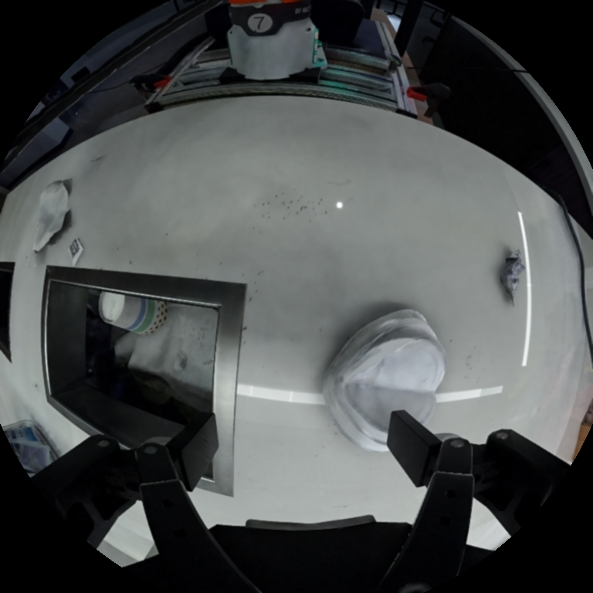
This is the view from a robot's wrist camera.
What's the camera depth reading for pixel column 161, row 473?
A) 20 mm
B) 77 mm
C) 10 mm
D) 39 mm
D
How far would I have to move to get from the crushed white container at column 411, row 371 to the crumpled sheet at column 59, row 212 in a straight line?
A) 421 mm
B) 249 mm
A
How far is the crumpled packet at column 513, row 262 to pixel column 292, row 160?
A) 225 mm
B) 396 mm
A
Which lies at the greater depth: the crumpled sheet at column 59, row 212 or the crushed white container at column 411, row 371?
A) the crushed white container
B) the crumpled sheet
B
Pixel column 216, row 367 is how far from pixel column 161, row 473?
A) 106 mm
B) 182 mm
A
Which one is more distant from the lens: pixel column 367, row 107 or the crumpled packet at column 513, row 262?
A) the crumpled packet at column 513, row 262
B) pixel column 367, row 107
B
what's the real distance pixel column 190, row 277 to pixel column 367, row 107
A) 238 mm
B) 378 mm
A
